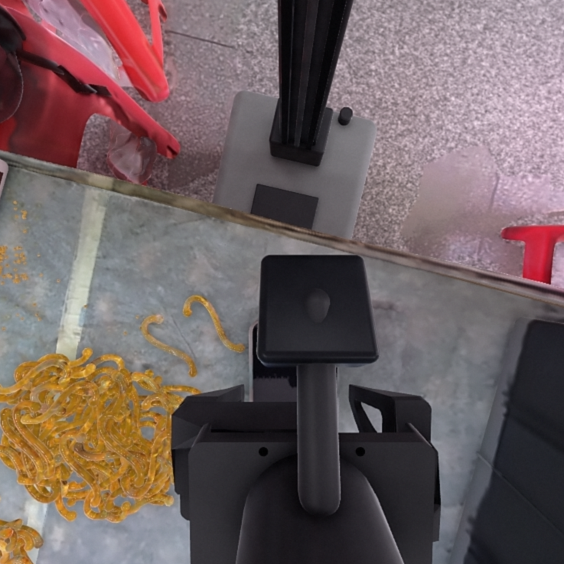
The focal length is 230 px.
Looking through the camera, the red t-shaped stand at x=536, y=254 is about 80.8 centimetres away.
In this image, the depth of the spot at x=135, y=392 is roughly 20.3 centimetres.
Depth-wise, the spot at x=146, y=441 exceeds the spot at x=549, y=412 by 4.1 centimetres.
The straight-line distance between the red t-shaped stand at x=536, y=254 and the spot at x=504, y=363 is 93.4 centimetres.
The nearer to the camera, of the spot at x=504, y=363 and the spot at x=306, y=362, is the spot at x=306, y=362.
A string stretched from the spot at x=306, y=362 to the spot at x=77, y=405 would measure 24.2 centimetres.
